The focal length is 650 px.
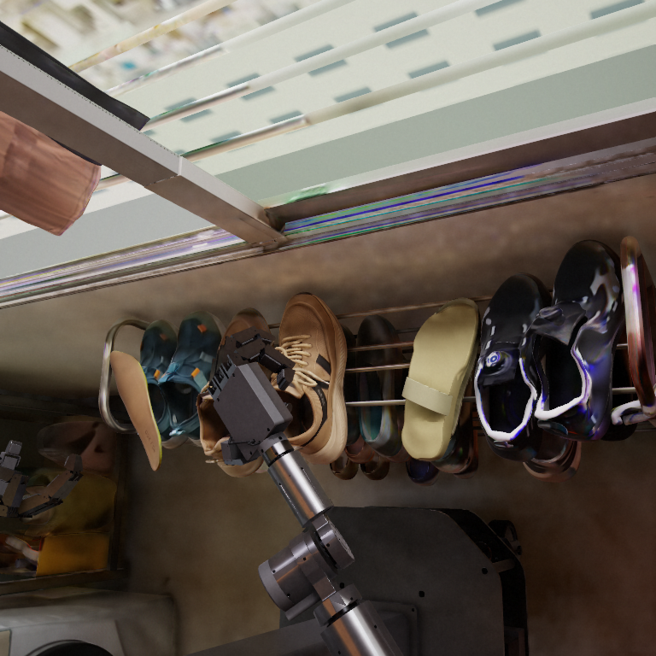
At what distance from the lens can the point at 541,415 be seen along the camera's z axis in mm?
817

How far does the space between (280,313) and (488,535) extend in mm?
685

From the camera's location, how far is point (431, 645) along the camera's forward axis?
4.224ft

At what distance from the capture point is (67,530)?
2098 mm

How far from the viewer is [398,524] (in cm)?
137.9

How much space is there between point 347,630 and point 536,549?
1.01m

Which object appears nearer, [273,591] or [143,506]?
[273,591]

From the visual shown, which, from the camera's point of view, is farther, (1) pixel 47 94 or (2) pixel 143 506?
(2) pixel 143 506

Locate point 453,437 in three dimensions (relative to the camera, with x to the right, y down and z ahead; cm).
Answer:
(21.8, 19.1, 112.8)

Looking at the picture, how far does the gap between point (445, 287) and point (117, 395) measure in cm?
176.7

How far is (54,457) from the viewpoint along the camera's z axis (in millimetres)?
2153

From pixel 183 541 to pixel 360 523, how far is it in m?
1.00

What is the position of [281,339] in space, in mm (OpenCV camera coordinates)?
(-80, 20, 1106)

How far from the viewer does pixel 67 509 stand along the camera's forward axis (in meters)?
2.10

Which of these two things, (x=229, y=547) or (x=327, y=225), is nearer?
(x=327, y=225)

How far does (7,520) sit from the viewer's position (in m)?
2.39

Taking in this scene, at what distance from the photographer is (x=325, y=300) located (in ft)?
3.99
